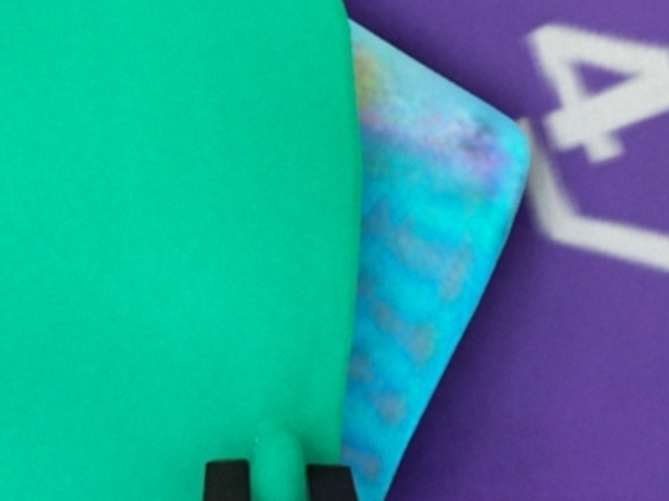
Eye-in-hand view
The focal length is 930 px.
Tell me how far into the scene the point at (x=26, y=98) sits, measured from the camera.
202 millimeters.
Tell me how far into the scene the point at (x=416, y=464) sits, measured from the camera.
212 millimeters.
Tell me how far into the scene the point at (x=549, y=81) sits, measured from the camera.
187 millimeters.
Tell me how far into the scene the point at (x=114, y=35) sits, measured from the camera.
187 millimeters.
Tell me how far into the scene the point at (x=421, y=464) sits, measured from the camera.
211 millimeters.
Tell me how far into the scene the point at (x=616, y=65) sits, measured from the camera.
182 millimeters.
